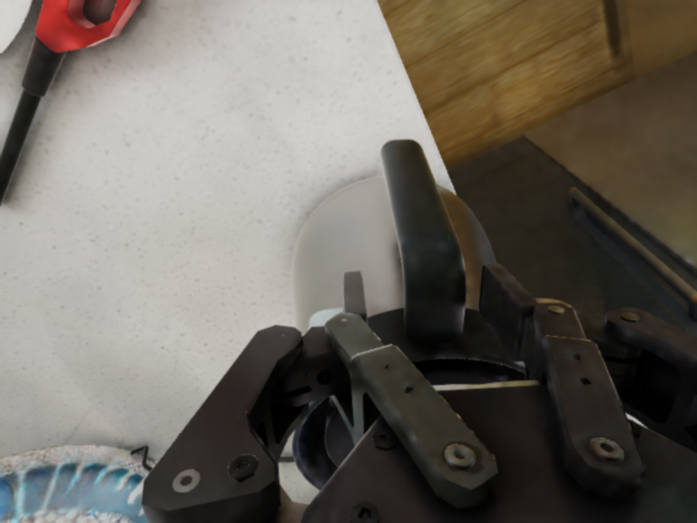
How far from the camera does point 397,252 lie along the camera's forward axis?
8.81 inches

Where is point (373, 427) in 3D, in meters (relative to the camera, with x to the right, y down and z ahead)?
(0.005, 0.036, 0.088)

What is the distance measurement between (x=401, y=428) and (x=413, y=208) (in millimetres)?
115

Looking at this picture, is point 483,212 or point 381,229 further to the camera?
point 483,212

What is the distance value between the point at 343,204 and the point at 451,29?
100.1 centimetres

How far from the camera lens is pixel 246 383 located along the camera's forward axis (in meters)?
0.10

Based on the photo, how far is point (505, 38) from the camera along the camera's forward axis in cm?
107.4

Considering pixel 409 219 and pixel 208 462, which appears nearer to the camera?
pixel 208 462

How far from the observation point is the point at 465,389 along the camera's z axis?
0.320 ft

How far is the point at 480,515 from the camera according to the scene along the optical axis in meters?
0.07

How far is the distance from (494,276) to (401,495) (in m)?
0.10

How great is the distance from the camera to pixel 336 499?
0.07 meters

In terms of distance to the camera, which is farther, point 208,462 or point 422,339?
point 422,339

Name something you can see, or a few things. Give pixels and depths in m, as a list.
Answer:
- red long lighter (64, 28): 0.228 m

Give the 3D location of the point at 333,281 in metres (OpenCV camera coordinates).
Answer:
(-0.008, 0.011, 0.229)

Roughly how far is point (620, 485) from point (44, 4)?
0.31 meters

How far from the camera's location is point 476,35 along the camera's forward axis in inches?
42.04

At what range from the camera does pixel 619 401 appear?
81 mm
